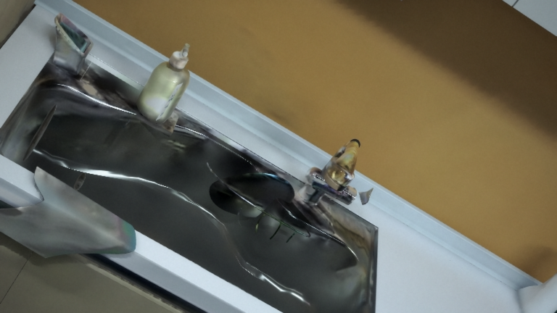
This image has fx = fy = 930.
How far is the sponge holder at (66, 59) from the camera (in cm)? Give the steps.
Physical size ≈ 9.5 cm
Edge pixels: (55, 64), (77, 27)
Size in the image = √((77 - 55)² + (64 - 27)²) = 43 px
Distance from the camera = focal length × physical size / size in the image = 930 × 9.5 / 43 = 205.5 cm
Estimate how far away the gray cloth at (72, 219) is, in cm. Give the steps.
Physical size ≈ 12.9 cm
Edge pixels: (50, 257), (86, 197)
Size in the image = √((86 - 50)² + (257 - 197)²) = 70 px
Distance from the camera = focal length × physical size / size in the image = 930 × 12.9 / 70 = 171.4 cm
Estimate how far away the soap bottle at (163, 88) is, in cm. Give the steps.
Physical size ≈ 19.5 cm
Edge pixels: (147, 118), (189, 44)
Size in the image = √((189 - 147)² + (118 - 44)²) = 85 px
Distance from the camera = focal length × physical size / size in the image = 930 × 19.5 / 85 = 213.4 cm
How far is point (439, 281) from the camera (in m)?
2.220
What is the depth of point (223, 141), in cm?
216.6
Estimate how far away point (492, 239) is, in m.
2.357
